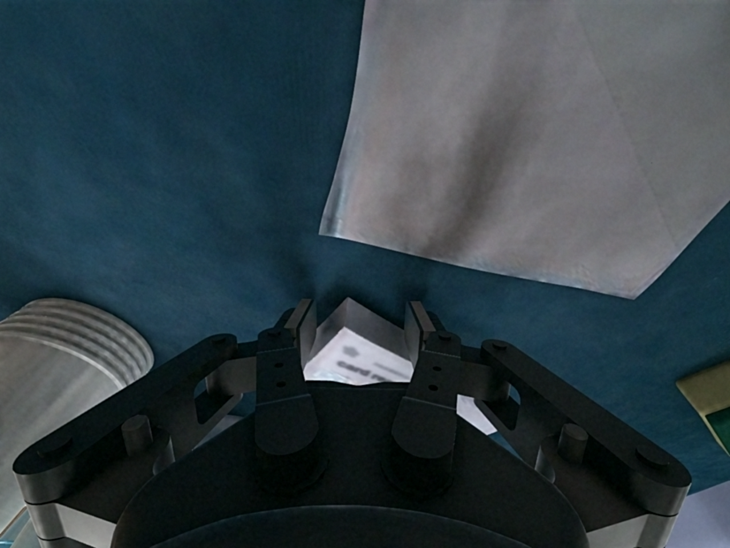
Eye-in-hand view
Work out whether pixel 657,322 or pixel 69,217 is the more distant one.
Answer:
pixel 657,322
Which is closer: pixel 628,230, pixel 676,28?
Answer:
pixel 676,28
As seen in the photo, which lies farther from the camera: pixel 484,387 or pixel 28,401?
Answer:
pixel 28,401
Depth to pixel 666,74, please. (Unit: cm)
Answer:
9.5 centimeters
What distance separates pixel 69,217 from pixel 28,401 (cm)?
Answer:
8.5 centimeters
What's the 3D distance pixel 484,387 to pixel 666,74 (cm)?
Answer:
11.8 centimeters
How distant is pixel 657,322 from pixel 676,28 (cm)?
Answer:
14.3 centimeters
